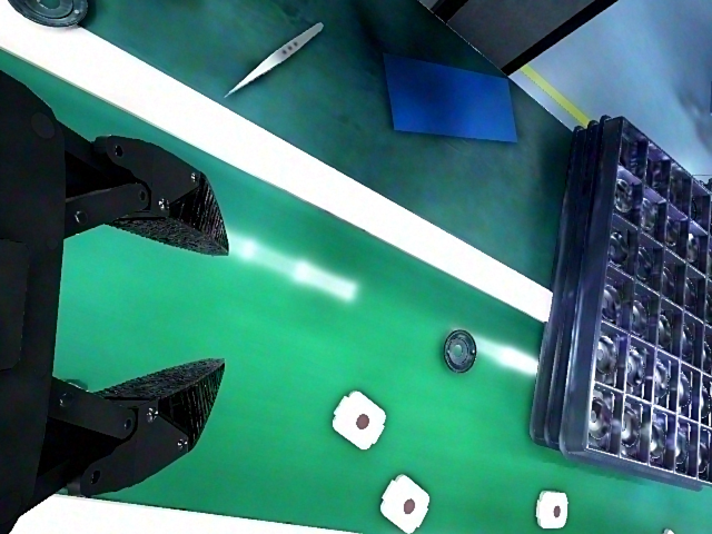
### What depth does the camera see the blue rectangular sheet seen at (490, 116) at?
approx. 44.5 centimeters

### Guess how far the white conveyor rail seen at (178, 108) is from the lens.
approx. 28.4 centimeters

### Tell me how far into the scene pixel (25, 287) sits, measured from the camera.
approx. 6.2 centimeters

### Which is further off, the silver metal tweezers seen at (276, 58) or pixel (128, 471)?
the silver metal tweezers seen at (276, 58)

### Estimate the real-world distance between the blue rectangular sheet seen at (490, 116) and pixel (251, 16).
approx. 28.7 centimeters

